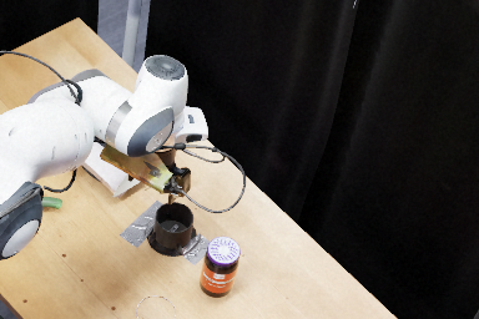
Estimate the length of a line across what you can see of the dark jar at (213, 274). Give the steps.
Actual span ≈ 6.9 cm
Endpoints: (201, 272), (234, 280)
Span in the image = √((234 − 201)² + (280 − 272)²) = 34 px
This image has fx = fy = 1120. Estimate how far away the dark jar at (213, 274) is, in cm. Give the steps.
Distance = focal length × actual span ÷ span in the image = 1120 × 6.9 ÷ 34 = 227.3 cm
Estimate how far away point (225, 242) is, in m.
2.22
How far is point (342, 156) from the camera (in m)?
2.76
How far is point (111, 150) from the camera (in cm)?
198.0
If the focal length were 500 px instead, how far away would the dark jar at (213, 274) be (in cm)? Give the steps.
Distance = focal length × actual span ÷ span in the image = 500 × 6.9 ÷ 34 = 101.5 cm
